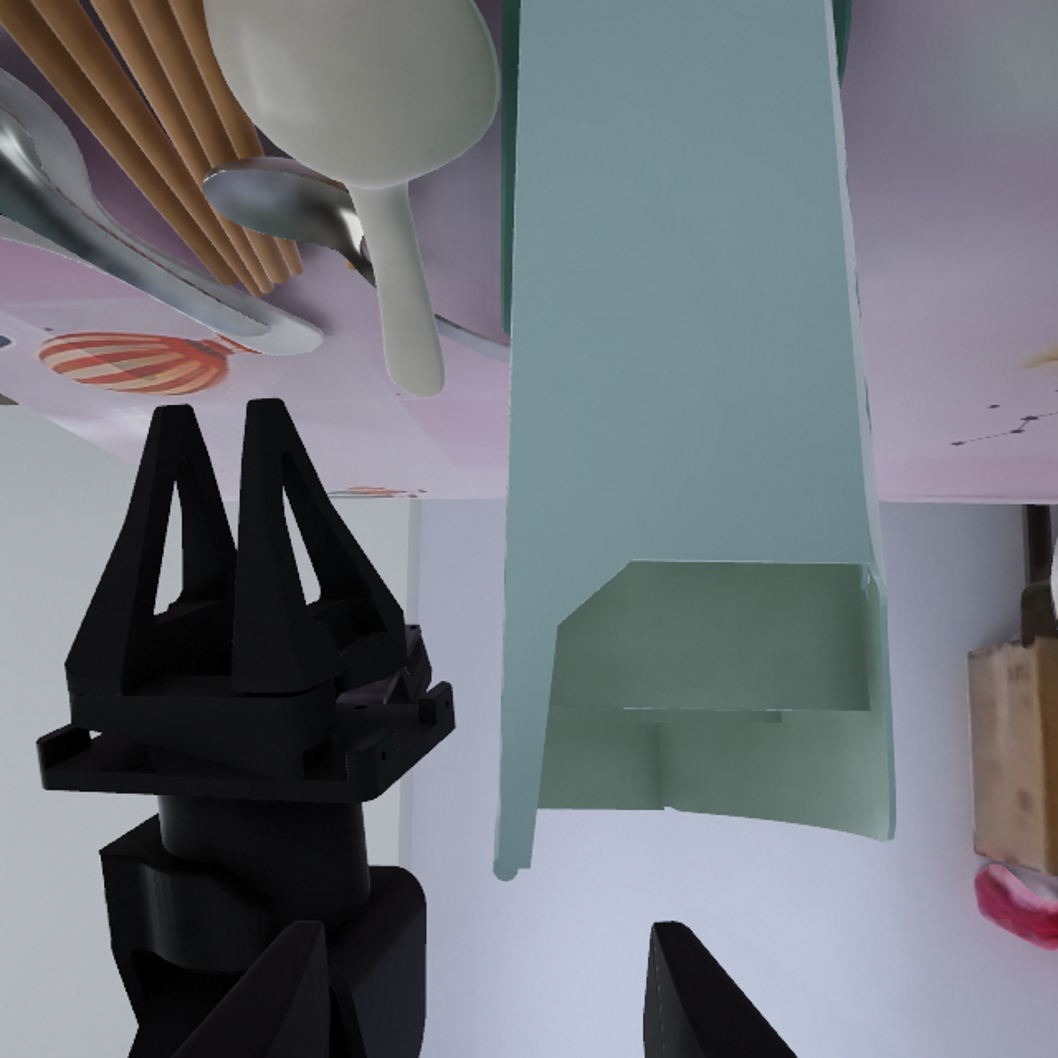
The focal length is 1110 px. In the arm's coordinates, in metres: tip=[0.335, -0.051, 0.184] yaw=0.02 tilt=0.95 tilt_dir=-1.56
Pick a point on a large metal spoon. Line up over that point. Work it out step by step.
Large metal spoon: at (38, 199)
Spot straight below the gripper: above the image
Gap right in the image ≈ -0.104 m
Gap up in the image ≈ -0.124 m
Image right, in the arm's axes = (cos(yaw), sin(yaw)) = (cos(0.02), sin(0.02)) = (1.000, 0.020)
Image up, in the arm's axes = (-sin(yaw), cos(yaw)) = (-0.020, 1.000)
Move = gap right × image right + gap up × image up = -0.104 × (1.000, 0.020) + (-0.124) × (-0.020, 1.000) = (-0.102, -0.126) m
Target = tip + move = (0.335, -0.051) + (-0.102, -0.126) = (0.233, -0.177) m
Distance to move = √((-0.102)² + (-0.126)²) = 0.162 m
Lined up before moving (within 0.02 m)? 0.162 ≥ 0.02, so no
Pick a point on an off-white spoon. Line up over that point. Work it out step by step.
Off-white spoon: at (382, 96)
Spot straight below the gripper: above the image
Gap right in the image ≈ -0.020 m
Gap up in the image ≈ -0.056 m
Image right, in the arm's axes = (cos(yaw), sin(yaw)) = (cos(0.02), sin(0.02)) = (1.000, 0.020)
Image up, in the arm's axes = (-sin(yaw), cos(yaw)) = (-0.020, 1.000)
Move = gap right × image right + gap up × image up = -0.020 × (1.000, 0.020) + (-0.056) × (-0.020, 1.000) = (-0.019, -0.056) m
Target = tip + move = (0.335, -0.051) + (-0.019, -0.056) = (0.316, -0.107) m
Distance to move = √((-0.019)² + (-0.056)²) = 0.059 m
Lined up before moving (within 0.02 m)? 0.059 ≥ 0.02, so no
